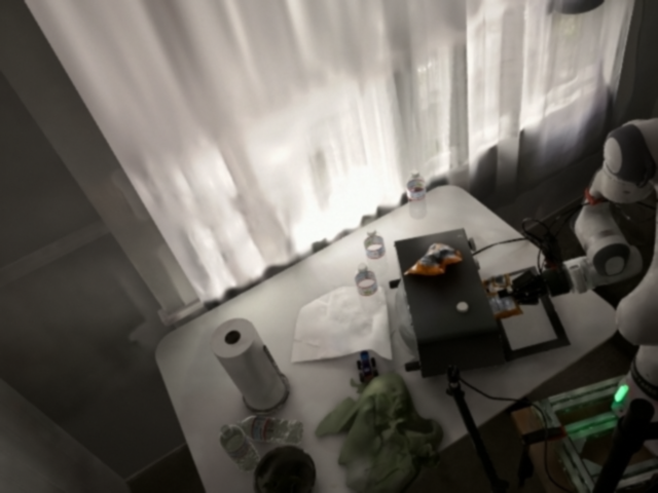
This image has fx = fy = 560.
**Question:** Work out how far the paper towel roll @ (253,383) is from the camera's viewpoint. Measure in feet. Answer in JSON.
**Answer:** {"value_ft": 4.7}

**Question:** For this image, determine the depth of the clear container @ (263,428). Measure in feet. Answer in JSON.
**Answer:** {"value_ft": 4.8}

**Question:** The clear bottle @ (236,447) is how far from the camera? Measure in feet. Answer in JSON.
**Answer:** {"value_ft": 4.4}

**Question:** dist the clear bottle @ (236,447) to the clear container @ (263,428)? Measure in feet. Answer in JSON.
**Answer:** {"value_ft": 0.4}

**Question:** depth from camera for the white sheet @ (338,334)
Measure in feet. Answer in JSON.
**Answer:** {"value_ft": 5.5}

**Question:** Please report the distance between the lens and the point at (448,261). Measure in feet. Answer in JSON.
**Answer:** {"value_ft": 4.8}

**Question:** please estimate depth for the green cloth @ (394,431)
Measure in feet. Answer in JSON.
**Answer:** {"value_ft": 4.6}

